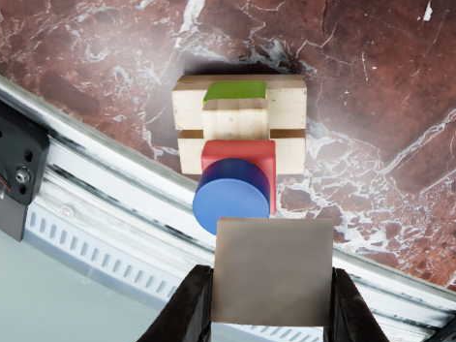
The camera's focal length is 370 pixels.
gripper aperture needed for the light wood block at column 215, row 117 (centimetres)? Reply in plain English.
roughly 1.9 cm
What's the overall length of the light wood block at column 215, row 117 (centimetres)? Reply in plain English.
About 2.9 cm, I think.
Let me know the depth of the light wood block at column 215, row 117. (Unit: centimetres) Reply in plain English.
Roughly 15.6 cm from the viewpoint.
